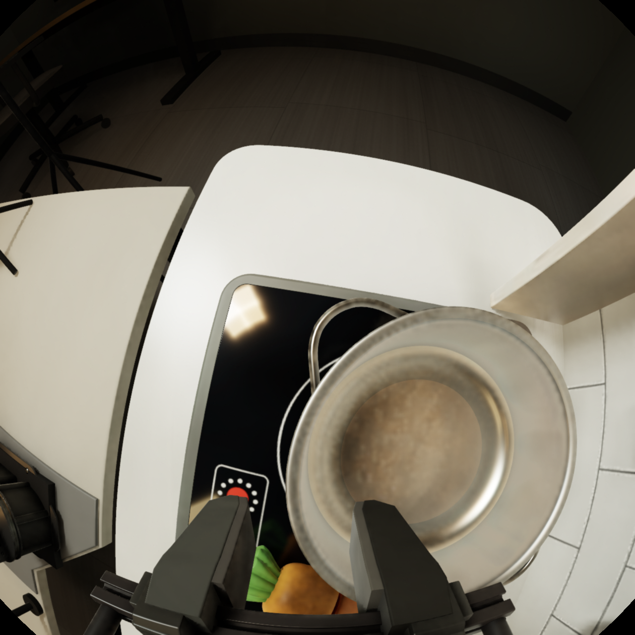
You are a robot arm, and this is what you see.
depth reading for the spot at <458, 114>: 41.1 inches
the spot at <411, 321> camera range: 3.9 inches
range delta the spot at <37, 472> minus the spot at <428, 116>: -31.7 inches
